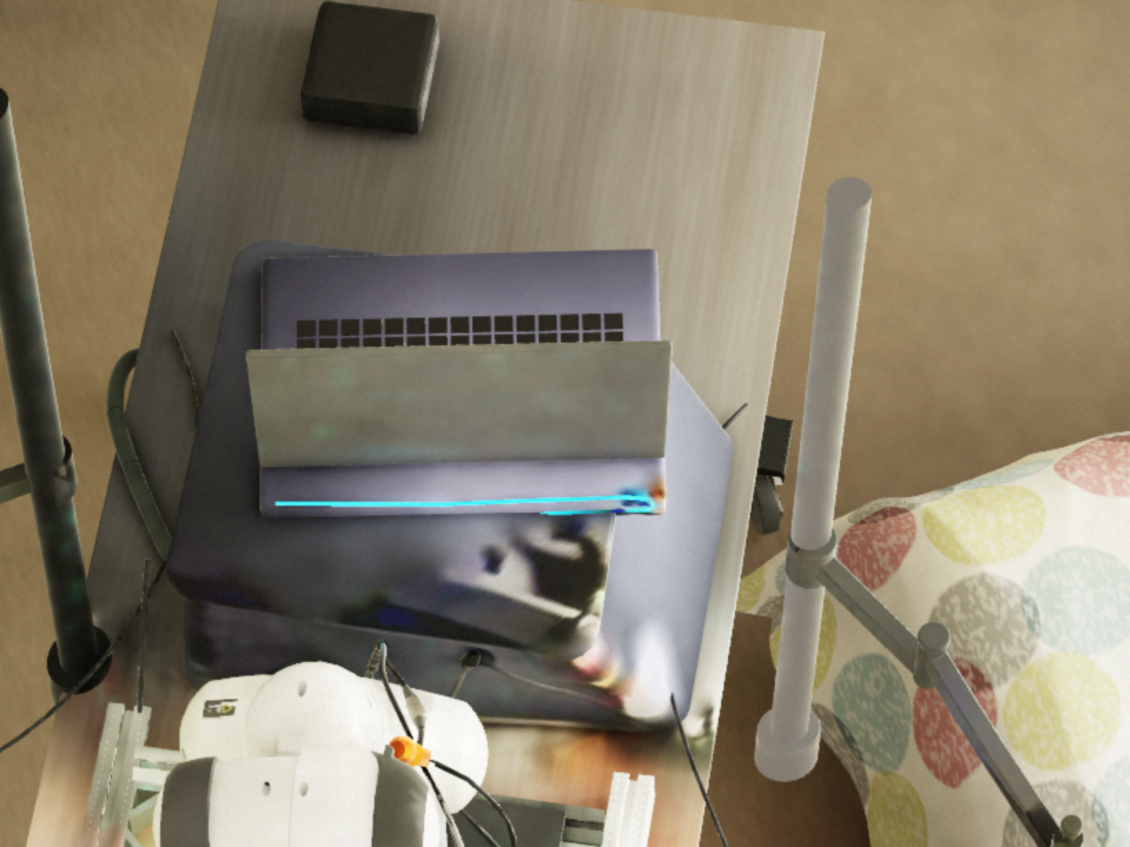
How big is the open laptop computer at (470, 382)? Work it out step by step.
Physical span ≈ 36.2 cm
Edge pixels: (250, 384), (669, 381)
Span in the image = √((669 - 250)² + (384 - 381)²) = 419 px
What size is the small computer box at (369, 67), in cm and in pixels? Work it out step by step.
Physical span ≈ 12.3 cm
Edge pixels: (308, 60), (432, 75)
Span in the image = √((432 - 308)² + (75 - 60)²) = 125 px
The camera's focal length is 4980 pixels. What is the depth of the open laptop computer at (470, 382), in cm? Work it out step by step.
Distance = focal length · physical span / span in the image = 4980 · 36.2 / 419 = 430.3 cm
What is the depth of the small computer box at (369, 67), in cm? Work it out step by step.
Distance = focal length · physical span / span in the image = 4980 · 12.3 / 125 = 490.0 cm
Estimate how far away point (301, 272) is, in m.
4.56
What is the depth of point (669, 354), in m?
4.25
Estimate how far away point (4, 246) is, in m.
4.00
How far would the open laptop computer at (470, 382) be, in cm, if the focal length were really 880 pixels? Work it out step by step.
Distance = focal length · physical span / span in the image = 880 · 36.2 / 419 = 76.0 cm
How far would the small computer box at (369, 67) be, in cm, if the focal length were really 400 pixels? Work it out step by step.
Distance = focal length · physical span / span in the image = 400 · 12.3 / 125 = 39.4 cm
